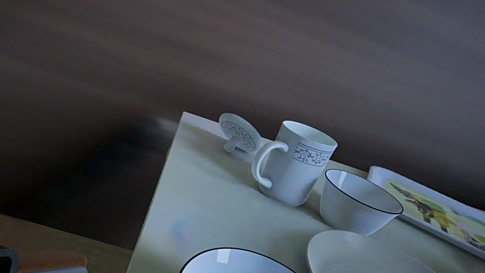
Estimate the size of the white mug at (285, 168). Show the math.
True size ≈ 12.5 cm
Endpoints: (269, 197), (309, 126)
Apparent size = √((309 − 269)² + (197 − 126)²) = 81 px
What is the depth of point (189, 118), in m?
0.70
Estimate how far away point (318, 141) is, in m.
0.51
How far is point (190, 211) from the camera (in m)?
0.40
